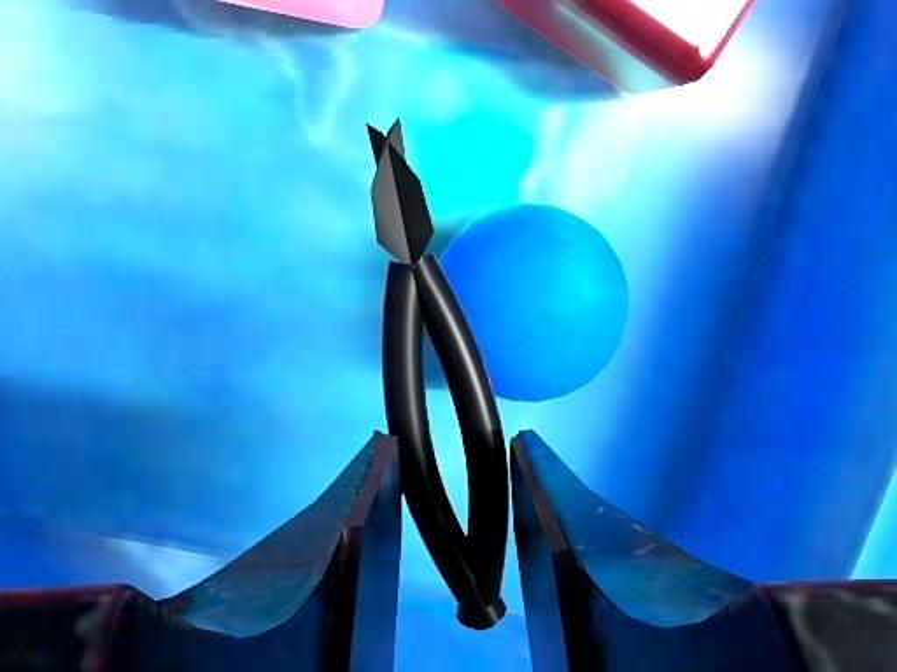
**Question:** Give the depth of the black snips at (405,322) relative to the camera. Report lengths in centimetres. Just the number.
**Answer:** 14.2

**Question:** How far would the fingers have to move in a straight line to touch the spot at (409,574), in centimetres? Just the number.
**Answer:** 13.6

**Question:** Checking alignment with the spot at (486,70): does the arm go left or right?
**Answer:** right

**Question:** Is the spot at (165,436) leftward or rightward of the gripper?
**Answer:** left

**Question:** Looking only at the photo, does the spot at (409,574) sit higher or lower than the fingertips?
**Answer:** lower

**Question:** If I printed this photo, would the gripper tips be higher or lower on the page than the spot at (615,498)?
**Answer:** higher

